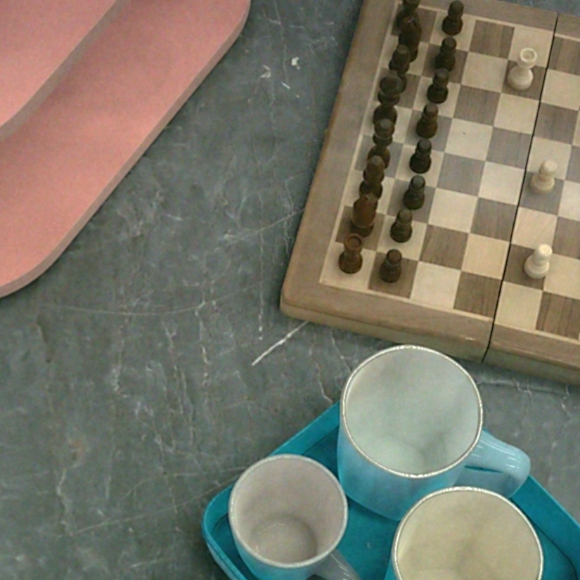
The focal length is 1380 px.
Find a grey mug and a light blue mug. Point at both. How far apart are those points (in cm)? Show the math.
Grey mug: pixel (285, 532), depth: about 89.2 cm
Light blue mug: pixel (425, 439), depth: about 91.2 cm
Difference across the image: about 11.1 cm
Depth difference = 91.2 - 89.2 = 2.0 cm
Straight-line distance = sqrt(difference across the image^2 + depth difference^2) = sqrt(11.1^2 + 2.0^2) = 11.3 cm
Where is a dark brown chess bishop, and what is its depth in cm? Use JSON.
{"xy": [370, 181], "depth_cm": 95.3}
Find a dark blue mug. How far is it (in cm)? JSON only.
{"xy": [492, 574], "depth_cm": 86.1}
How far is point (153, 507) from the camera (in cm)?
90.9
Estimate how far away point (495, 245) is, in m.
0.96
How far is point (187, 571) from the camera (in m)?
0.89
